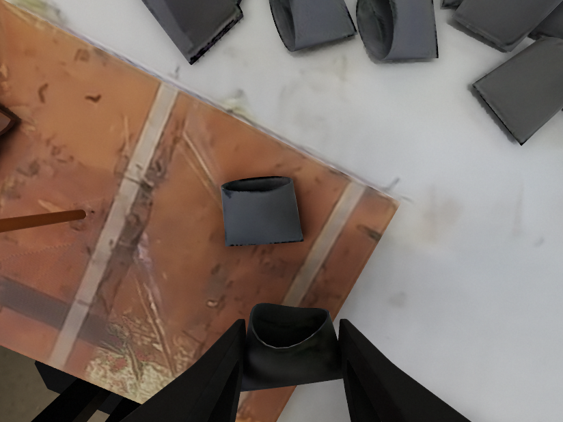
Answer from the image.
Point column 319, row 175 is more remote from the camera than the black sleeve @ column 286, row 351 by 0.05 m.
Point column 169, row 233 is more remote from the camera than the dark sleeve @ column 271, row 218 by 0.02 m.
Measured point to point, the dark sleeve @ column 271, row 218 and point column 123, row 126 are 0.09 m apart.
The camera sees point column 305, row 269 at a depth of 0.13 m.
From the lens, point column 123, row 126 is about 0.13 m away.
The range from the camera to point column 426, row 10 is 0.11 m.
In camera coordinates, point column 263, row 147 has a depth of 0.13 m.
